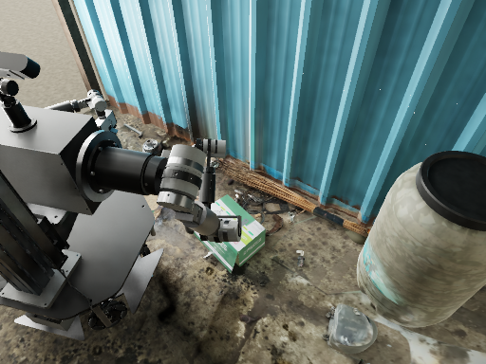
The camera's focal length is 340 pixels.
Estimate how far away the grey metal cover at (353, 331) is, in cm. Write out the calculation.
Actual size ~ 16.8 cm
Edge pixels: (329, 324), (375, 339)
Apparent size = sqrt((375 - 329)**2 + (339 - 324)**2) = 48 px
Distance = focal length * actual size / apparent size = 340 * 16.8 / 48 = 119.0 cm
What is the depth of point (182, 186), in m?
0.875
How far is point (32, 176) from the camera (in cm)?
94.0
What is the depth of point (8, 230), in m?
0.895
